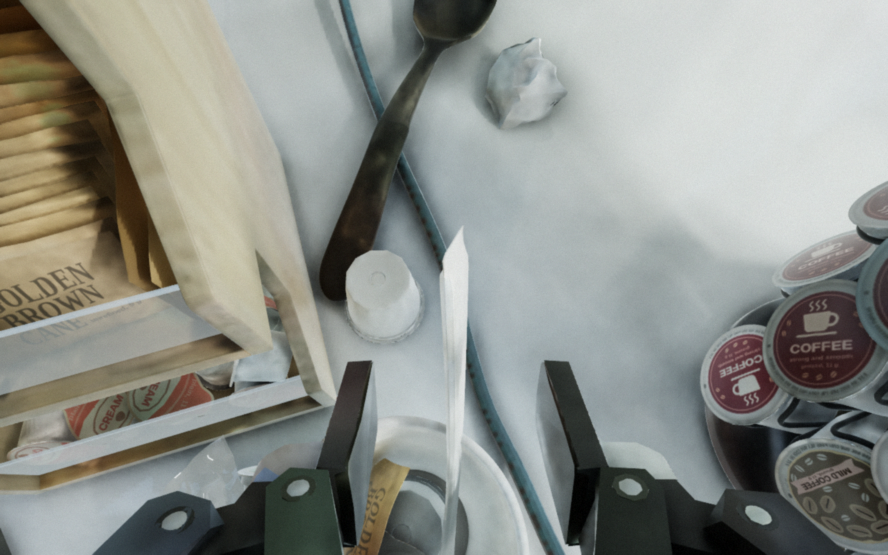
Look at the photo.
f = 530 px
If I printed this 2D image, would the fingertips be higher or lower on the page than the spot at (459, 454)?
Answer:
In the 2D image, the fingertips appear higher than the spot at (459, 454).
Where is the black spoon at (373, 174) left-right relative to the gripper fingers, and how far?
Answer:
That's 0.048 m left.
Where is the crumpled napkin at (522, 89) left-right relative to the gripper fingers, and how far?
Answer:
That's 0.050 m right.
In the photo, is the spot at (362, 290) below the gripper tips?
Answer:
No.
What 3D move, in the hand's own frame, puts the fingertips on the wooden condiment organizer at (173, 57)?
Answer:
You'd move 0.088 m left, 0.075 m up and 0.067 m forward.
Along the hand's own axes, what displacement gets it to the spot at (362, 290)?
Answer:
In the end effector's own frame, reaching the spot at (362, 290) takes a move of 0.048 m left, 0.047 m down and 0.149 m forward.
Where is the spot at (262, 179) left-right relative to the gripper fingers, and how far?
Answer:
That's 0.096 m left.
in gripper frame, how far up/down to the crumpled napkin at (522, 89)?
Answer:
The gripper's vertical error to the crumpled napkin at (522, 89), expressed in its own frame, is 0.045 m up.
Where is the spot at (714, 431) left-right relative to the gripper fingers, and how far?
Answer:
That's 0.149 m right.
